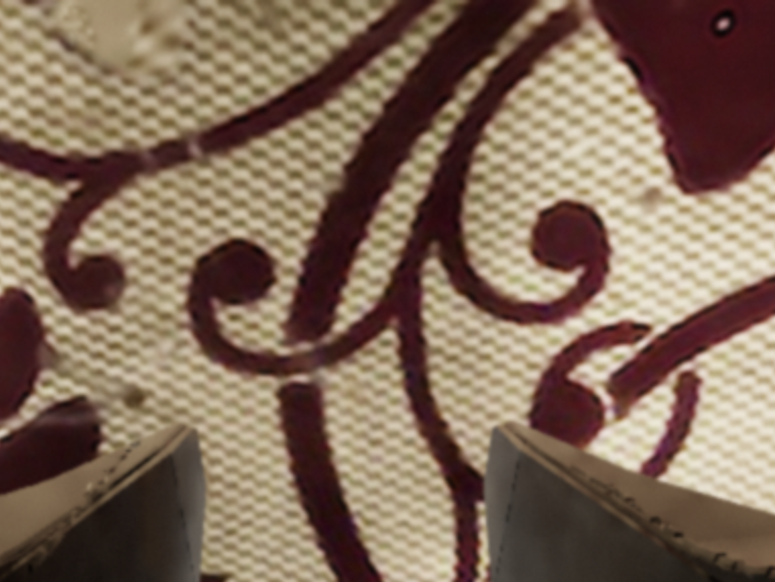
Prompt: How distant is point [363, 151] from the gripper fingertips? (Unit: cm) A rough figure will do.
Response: roughly 6 cm

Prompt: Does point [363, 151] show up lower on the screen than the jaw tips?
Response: no

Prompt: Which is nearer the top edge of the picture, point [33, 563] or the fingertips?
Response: the fingertips

